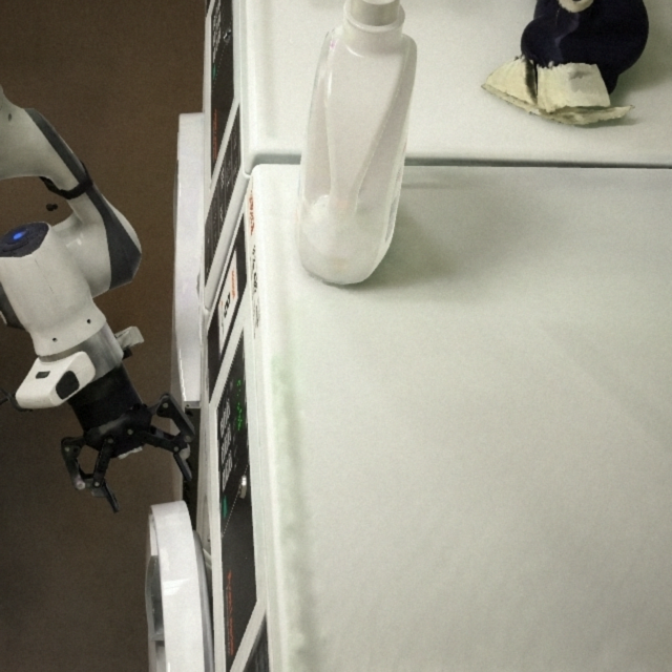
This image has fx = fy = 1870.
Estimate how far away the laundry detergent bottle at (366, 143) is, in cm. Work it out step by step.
True size ~ 10.3 cm
Endpoints: (304, 135), (406, 149)
Size in the image = sqrt((406 - 304)**2 + (149 - 135)**2) = 103 px
Depth = focal length * true size / size in the image = 1870 * 10.3 / 103 = 187.0 cm
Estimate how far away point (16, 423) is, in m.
3.184
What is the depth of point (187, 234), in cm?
240.1
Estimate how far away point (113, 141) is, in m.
3.702
